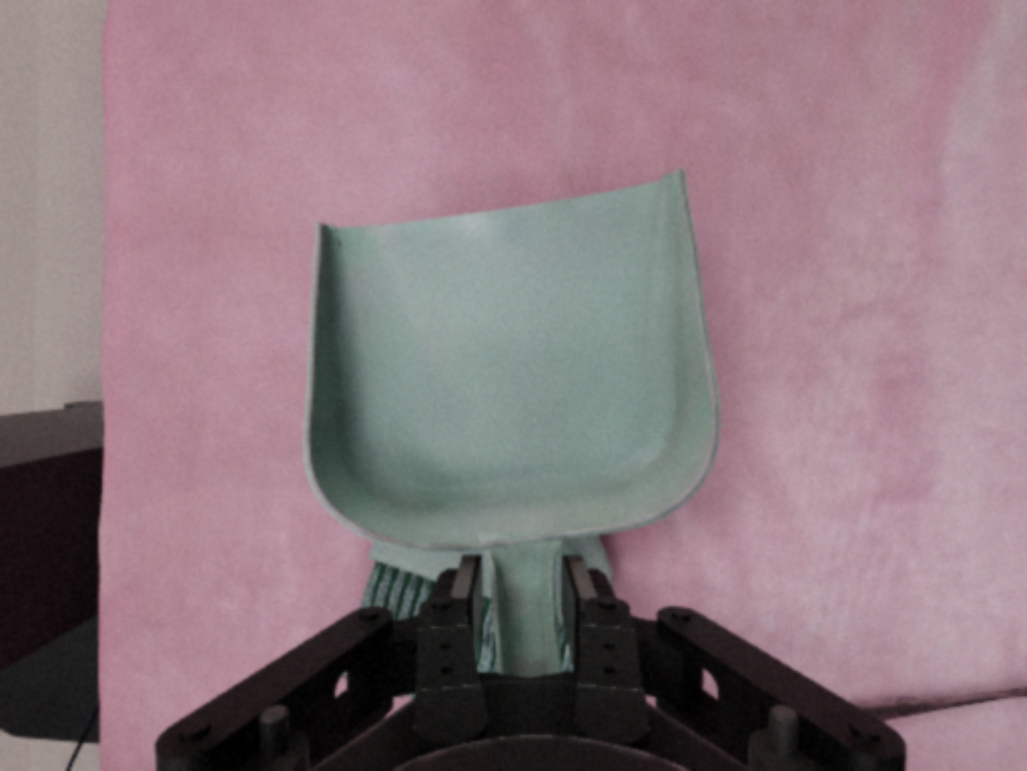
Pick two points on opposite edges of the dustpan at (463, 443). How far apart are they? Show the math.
Actual size ~ 14.4 cm
Opposite edges: (304, 468), (719, 404)
Apparent size = sqrt((719 - 304)**2 + (468 - 404)**2) = 420 px
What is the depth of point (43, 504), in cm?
37.4
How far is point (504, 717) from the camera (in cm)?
10.2
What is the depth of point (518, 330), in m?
0.206
